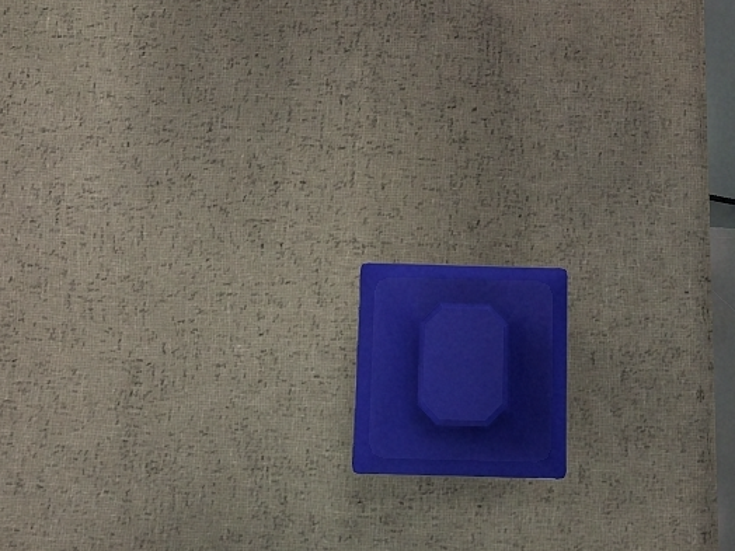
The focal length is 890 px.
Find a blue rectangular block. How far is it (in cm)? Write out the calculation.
Location: (421, 344)
Edges: (458, 476), (464, 264)
Size in pixels = √((464 − 458)² + (476 − 264)²) = 212 px
Physical size ≈ 4.4 cm
Distance from the camera = focal length × physical size / size in pixels = 890 × 4.4 / 212 = 18.5 cm
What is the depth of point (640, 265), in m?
0.267
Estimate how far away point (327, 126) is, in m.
0.273
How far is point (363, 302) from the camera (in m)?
0.187
